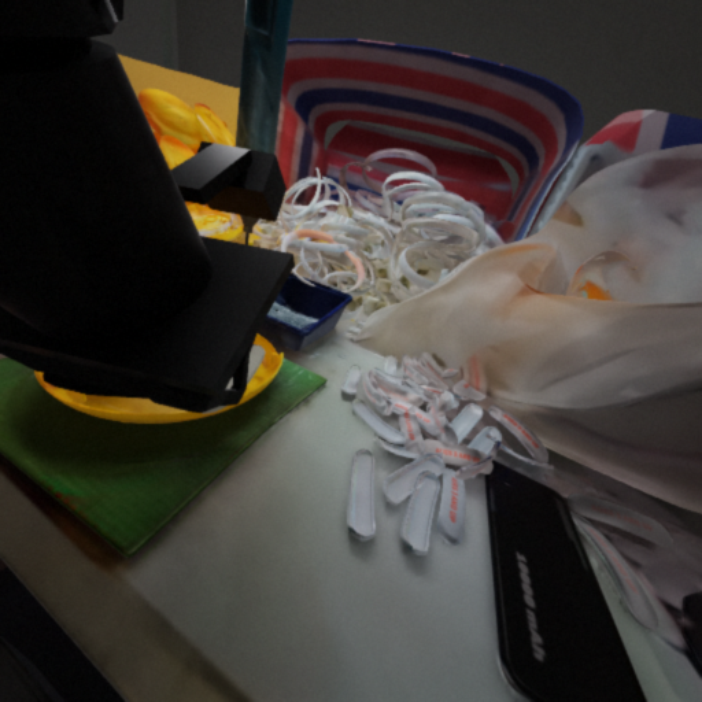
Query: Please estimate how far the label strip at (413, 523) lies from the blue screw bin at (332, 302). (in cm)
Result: 36.8 centimeters.
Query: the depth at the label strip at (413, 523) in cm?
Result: 18.6 centimeters.
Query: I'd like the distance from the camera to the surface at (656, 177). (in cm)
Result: 39.1 centimeters.
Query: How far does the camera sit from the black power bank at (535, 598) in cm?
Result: 15.8 centimeters.
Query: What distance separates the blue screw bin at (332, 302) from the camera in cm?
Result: 46.6 centimeters.
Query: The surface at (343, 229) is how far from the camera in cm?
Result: 57.9 centimeters.
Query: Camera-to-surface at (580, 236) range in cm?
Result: 43.5 centimeters.
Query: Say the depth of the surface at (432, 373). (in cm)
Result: 36.0 centimeters.
